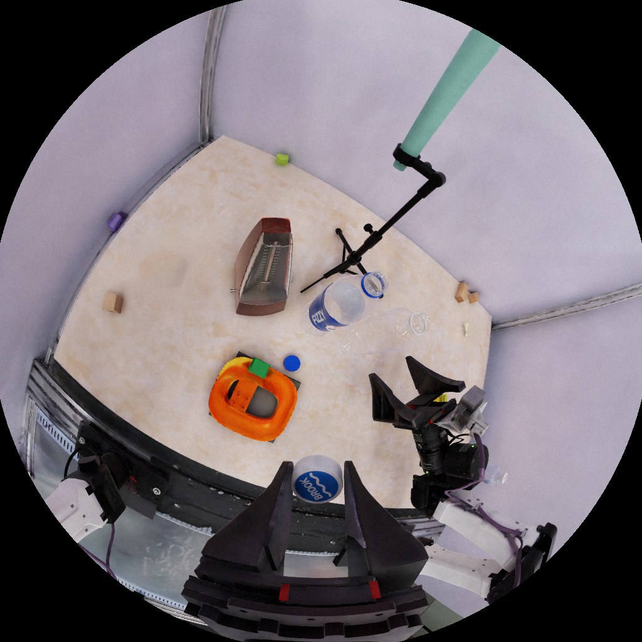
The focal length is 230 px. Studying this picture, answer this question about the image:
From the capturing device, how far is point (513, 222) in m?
0.370

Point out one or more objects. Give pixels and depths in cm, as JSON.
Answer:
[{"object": "brown metronome", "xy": [272, 226], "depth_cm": 23.3}, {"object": "clear bottle", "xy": [362, 290], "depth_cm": 24.9}, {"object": "green rod", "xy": [416, 136], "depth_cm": 18.3}]

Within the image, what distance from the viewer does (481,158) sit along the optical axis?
295 mm

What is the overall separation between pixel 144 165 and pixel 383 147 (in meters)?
0.553

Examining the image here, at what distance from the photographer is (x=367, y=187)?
50.2 centimetres

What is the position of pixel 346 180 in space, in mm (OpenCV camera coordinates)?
(65, -361, 505)

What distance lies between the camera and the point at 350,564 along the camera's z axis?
6.7 centimetres

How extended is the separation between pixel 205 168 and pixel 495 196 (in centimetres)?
68.6

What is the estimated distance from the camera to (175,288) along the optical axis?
14.24 inches

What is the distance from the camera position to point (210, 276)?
1.280 ft

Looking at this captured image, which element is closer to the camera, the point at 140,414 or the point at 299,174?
the point at 140,414

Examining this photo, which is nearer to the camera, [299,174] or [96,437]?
[96,437]

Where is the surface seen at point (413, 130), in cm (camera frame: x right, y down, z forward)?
(10.5, -21.7, 18.0)

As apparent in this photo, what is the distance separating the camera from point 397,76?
0.219 meters

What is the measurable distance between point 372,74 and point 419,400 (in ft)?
2.006

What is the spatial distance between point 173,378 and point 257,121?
2.008 feet

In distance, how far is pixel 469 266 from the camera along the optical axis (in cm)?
57.6

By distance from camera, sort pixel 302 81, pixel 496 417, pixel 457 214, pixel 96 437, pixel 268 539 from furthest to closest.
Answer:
pixel 496 417
pixel 457 214
pixel 302 81
pixel 96 437
pixel 268 539
